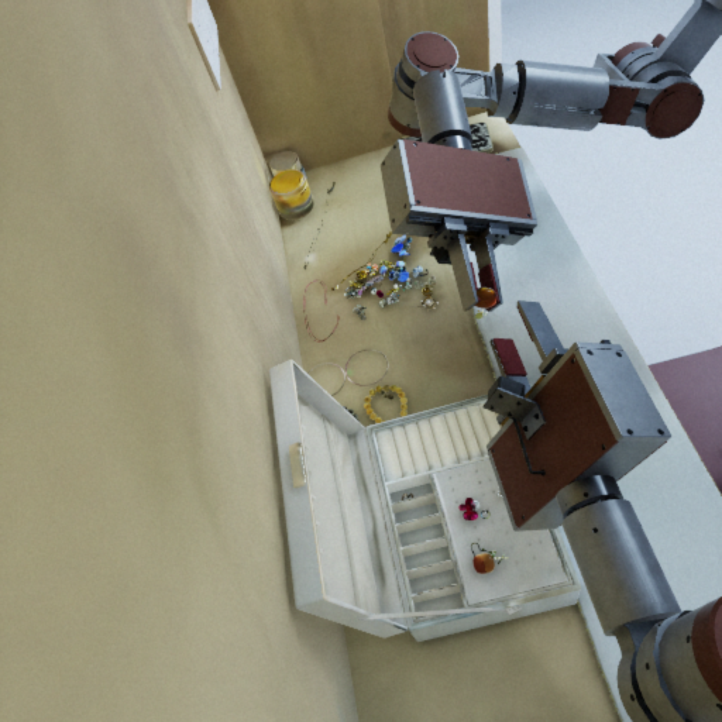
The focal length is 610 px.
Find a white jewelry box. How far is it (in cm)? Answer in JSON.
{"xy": [337, 546], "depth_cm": 57.8}
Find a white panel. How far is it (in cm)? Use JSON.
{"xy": [206, 21], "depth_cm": 80.3}
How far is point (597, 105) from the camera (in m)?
0.732
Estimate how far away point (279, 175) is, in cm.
103.5
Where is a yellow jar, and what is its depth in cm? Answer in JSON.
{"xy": [305, 207], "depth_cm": 103.8}
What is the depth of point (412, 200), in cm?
58.7
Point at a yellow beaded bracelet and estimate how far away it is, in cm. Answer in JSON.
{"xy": [372, 391], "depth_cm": 81.2}
